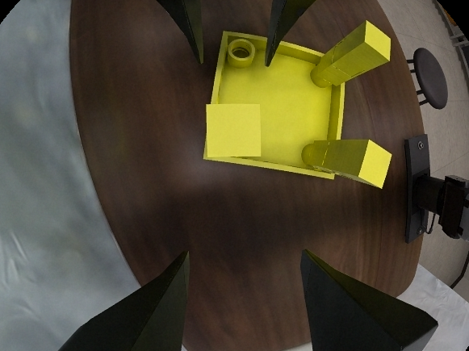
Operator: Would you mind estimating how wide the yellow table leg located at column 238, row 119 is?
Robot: roughly 3.0 centimetres
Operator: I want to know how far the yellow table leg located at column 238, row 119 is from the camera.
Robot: roughly 10.2 centimetres
